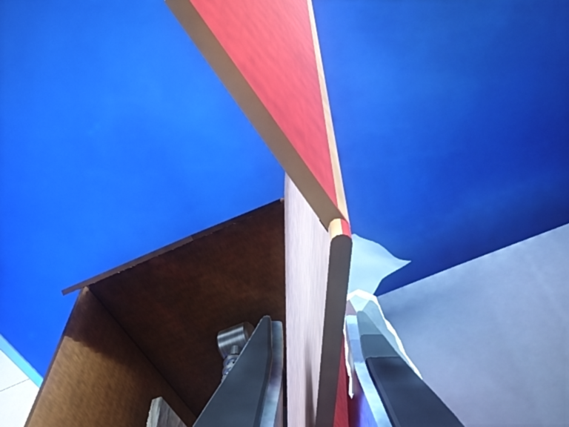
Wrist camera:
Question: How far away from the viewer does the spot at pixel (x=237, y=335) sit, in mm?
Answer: 326 mm

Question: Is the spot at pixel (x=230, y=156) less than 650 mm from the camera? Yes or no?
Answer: Yes

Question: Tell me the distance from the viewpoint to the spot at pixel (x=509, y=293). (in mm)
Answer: 424 mm

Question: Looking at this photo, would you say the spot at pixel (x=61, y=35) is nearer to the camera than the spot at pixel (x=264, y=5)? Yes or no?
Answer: No

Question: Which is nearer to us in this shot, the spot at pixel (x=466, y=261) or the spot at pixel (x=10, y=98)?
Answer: The spot at pixel (x=10, y=98)

